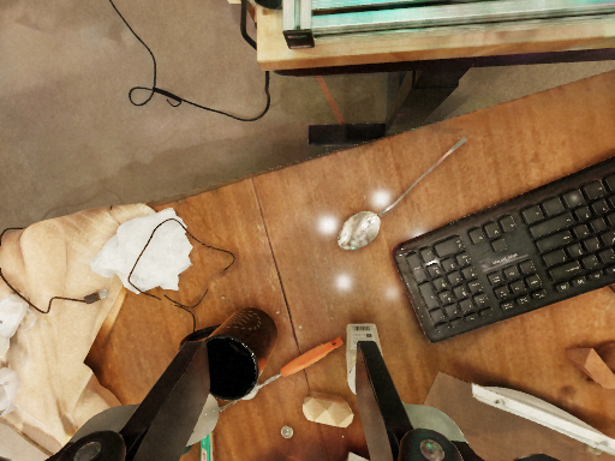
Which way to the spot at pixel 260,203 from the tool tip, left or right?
left
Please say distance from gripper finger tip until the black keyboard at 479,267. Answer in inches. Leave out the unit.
13.6
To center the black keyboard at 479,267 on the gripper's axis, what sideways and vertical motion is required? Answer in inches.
9.1 right, then 1.9 down
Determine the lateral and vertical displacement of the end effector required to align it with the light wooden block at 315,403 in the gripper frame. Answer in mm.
20 right, then 252 down
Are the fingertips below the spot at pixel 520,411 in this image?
no
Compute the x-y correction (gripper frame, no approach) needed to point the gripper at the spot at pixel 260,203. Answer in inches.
2.4 left, then 1.1 up
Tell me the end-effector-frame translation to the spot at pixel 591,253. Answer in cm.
35.1 right, then 2.5 down, then 23.5 forward
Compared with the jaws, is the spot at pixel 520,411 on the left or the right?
right
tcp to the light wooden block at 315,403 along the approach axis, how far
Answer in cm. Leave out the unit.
25.5
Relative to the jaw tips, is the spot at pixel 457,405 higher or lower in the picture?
lower
